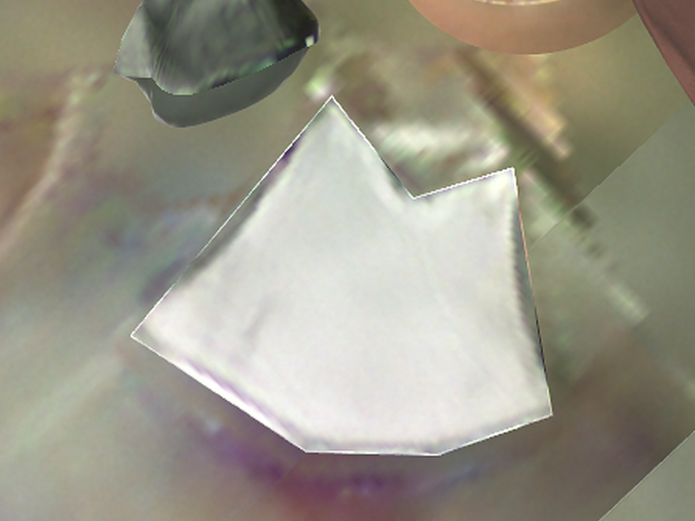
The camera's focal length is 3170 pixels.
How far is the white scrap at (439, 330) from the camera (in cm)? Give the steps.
Physical size: about 11.9 cm
Edge pixels: (242, 200), (551, 404)
Apparent size = sqrt((551 - 242)^2 + (404 - 200)^2) = 370 px
Distance from the camera = focal length * physical size / apparent size = 3170 * 11.9 / 370 = 102.0 cm
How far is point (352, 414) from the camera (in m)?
0.98
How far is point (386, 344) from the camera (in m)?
0.99
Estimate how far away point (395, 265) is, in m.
1.00
